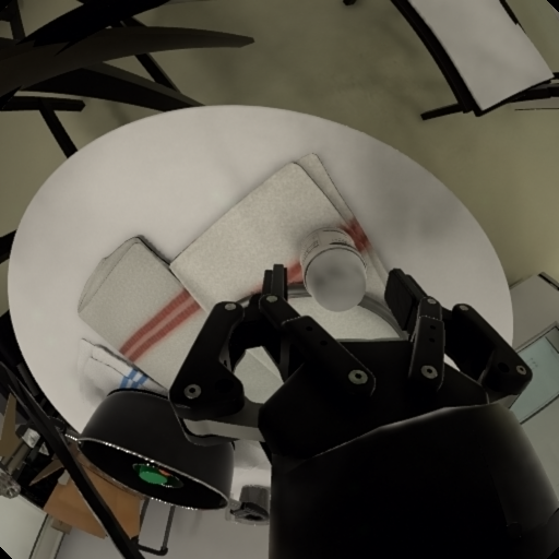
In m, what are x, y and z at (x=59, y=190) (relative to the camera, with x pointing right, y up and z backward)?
(-0.232, 0.094, -0.202)

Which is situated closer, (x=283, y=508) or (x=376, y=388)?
(x=283, y=508)

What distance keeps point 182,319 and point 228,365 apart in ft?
0.546

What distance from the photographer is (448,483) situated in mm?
28

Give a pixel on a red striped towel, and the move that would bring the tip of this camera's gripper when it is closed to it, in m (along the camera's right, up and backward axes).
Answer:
(133, 293), offset (-0.185, -0.015, -0.070)

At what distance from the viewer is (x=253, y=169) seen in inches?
7.66

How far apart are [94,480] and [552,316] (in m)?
1.870

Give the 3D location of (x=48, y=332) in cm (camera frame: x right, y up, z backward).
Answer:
(-35.8, -8.2, -29.8)

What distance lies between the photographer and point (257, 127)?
179 mm

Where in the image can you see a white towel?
(117,373)

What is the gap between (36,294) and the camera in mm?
266

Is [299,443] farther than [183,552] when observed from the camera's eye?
No

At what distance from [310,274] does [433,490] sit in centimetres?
14.3

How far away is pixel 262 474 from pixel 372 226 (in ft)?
1.654

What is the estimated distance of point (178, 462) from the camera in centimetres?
23.9

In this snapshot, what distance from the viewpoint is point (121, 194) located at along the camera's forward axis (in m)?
0.205

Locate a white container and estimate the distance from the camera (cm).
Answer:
(321, 245), 17.3 cm

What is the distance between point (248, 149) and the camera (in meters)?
0.187

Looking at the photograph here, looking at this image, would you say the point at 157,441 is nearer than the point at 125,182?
No

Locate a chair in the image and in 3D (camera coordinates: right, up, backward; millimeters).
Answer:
(494,78), at (466, 437, -321)

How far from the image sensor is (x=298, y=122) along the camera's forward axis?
0.176 metres
